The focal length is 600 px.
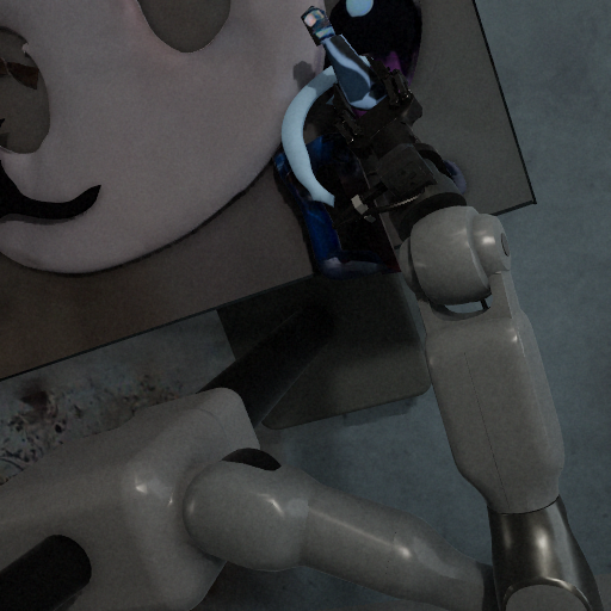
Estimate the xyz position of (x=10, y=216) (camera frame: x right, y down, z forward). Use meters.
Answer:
(-0.522, -0.157, 1.056)

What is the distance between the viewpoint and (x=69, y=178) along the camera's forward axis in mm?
1013

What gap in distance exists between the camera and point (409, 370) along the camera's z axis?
1.706 meters

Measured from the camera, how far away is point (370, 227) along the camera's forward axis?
0.875m

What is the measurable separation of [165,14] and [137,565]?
0.781m

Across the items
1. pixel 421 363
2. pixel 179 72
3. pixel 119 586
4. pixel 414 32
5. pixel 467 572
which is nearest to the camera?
pixel 467 572

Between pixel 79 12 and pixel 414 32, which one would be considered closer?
pixel 414 32

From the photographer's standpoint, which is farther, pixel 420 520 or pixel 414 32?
pixel 414 32

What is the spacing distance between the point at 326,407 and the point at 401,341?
313 millimetres

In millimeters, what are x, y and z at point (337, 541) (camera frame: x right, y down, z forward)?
(33, 245, 622)

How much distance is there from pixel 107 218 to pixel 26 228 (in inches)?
6.53

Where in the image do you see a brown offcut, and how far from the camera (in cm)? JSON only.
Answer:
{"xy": [19, 74], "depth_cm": 101.1}

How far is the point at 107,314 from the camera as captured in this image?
1.075 meters

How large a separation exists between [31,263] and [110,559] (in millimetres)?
595

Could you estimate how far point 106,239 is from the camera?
40.07 inches

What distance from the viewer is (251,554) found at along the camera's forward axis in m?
0.632

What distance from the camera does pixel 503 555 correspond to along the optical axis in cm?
56.7

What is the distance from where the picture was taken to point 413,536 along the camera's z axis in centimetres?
61.5
